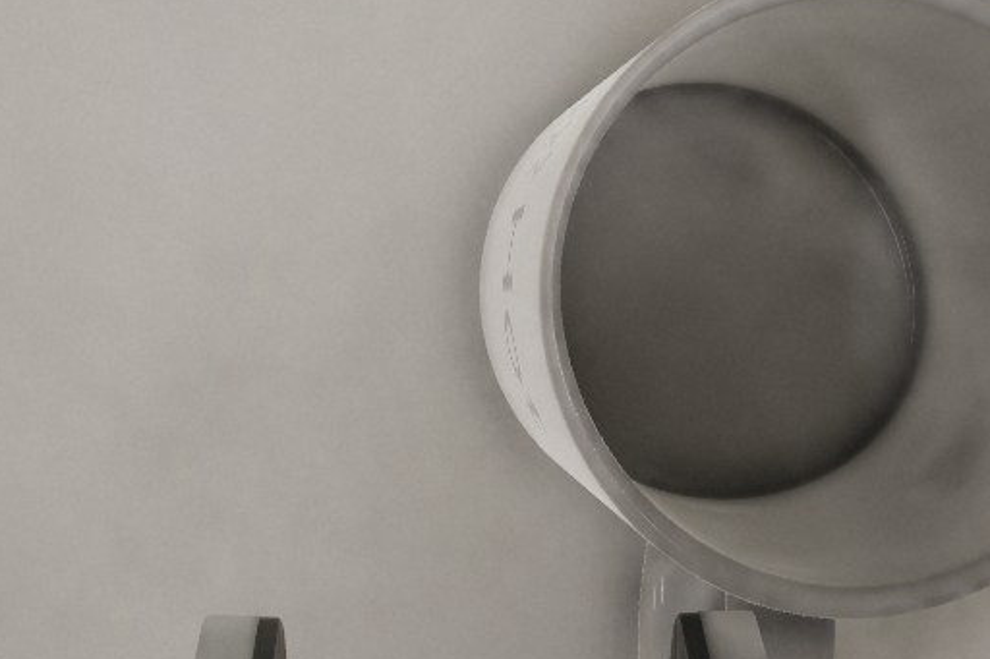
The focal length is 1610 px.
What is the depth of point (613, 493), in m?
0.203
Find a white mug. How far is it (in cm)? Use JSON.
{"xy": [830, 366], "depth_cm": 29.0}
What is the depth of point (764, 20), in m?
0.217
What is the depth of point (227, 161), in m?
0.295
